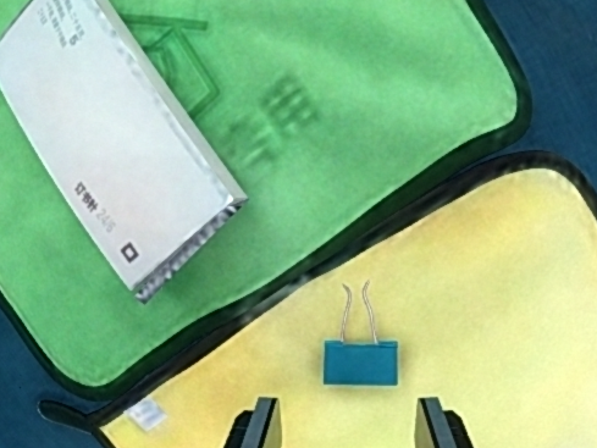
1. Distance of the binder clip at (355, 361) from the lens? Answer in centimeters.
18.4 cm
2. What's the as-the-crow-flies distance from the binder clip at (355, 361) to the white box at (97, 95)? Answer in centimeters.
15.3 cm
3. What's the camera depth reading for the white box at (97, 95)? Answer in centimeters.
15.7 cm
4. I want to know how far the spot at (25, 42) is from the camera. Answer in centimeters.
15.7 cm
